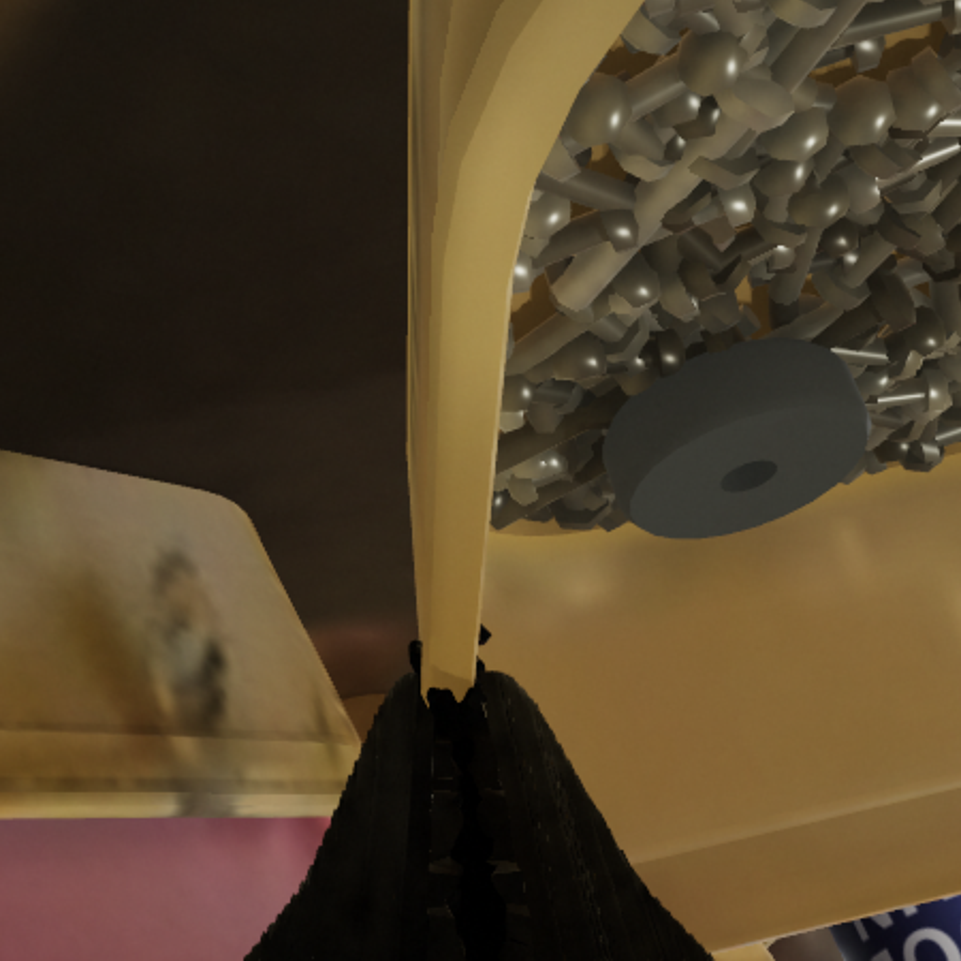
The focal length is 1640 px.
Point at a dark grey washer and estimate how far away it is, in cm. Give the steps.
Location: (795, 438)
Edge pixels: (611, 484), (860, 391)
Span in pixels = √((860 − 611)² + (484 − 391)²) = 266 px
Real span ≈ 3.0 cm
Depth = focal length × real span / span in pixels = 1640 × 3.0 / 266 = 18.5 cm
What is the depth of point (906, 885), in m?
0.206
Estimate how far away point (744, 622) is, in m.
0.218
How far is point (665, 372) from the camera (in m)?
0.184
